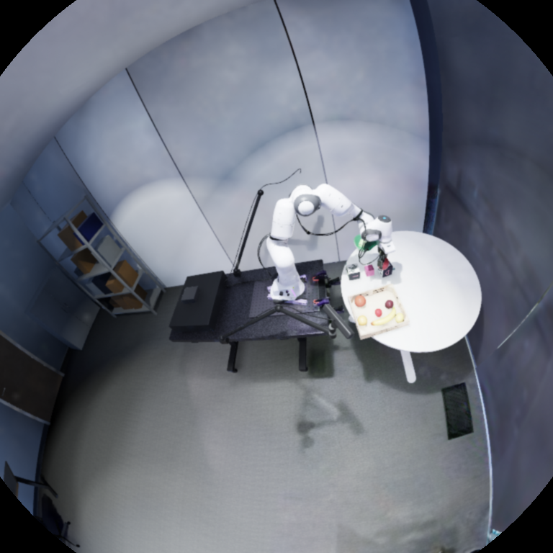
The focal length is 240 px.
Need to know the nearer one: point (279, 329) or point (225, 227).
That would be point (279, 329).
Range to point (380, 312)?
Point (380, 312) sits about 1.26 m away.
From this vantage point, how far off is point (312, 497)?
Point (312, 497) sits about 1.19 m away.
Please give distance of point (225, 227) from point (479, 443).
That's roughly 3.11 m.
Is point (241, 478) less than 0.8 m away from where the picture was taken?
No
Estimate the distance from the camera to point (479, 443).
Its depth is about 0.99 m.
